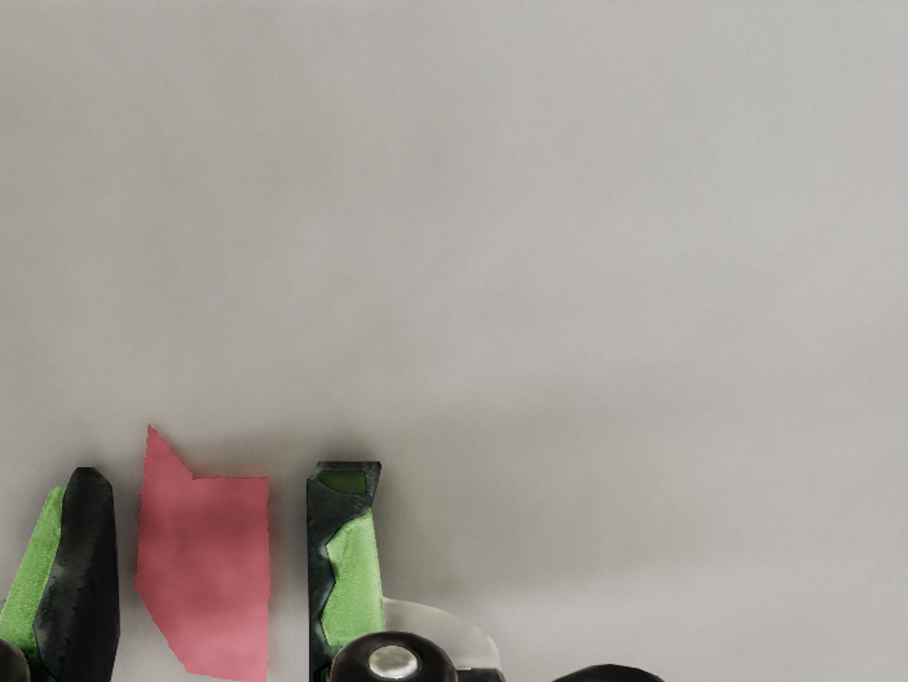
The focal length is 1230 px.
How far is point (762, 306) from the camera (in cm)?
14.9
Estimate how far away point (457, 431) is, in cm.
15.6
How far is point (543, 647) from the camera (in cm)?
17.0
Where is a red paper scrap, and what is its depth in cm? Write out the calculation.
Location: (189, 548)
Edge pixels: (137, 552), (268, 555)
Apparent size = √((268 − 137)² + (555 − 552)²) = 131 px
Physical size ≈ 1.7 cm
Depth = focal length × physical size ÷ apparent size = 1230 × 1.7 ÷ 131 = 16.0 cm
